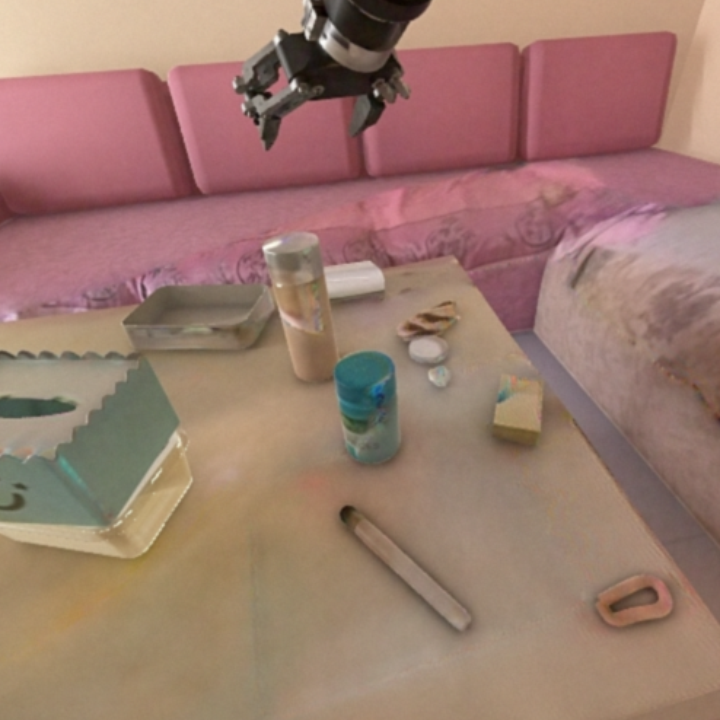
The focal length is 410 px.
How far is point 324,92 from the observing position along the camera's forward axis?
12.47 inches

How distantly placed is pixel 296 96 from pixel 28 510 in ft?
1.263

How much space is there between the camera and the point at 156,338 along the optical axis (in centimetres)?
67.8

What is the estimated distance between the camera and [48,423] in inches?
13.48

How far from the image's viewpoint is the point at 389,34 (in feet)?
0.854

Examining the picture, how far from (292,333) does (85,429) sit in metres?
0.259

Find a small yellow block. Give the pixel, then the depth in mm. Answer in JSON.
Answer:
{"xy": [516, 414], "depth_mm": 458}

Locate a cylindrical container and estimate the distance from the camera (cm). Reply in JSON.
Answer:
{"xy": [315, 338], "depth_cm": 54.3}

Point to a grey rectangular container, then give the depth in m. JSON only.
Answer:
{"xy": [153, 322], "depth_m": 0.761}

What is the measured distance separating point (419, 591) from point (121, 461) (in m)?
0.273

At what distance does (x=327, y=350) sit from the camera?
562mm

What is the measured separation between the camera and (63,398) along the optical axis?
366 millimetres

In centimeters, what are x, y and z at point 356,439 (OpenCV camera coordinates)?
(-0.3, 8.5, 43.9)

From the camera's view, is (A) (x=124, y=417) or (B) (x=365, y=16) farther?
(A) (x=124, y=417)

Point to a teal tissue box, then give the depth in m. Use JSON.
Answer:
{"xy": [60, 487], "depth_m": 0.322}

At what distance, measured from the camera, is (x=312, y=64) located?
28.5 centimetres

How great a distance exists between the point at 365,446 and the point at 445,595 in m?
0.162

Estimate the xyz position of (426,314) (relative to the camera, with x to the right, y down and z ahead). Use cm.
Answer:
(10.9, -7.4, 65.9)

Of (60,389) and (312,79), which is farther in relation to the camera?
(60,389)

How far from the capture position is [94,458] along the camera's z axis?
1.104 ft

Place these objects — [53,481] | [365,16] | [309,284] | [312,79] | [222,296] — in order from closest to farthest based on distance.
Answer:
[365,16] → [312,79] → [53,481] → [309,284] → [222,296]
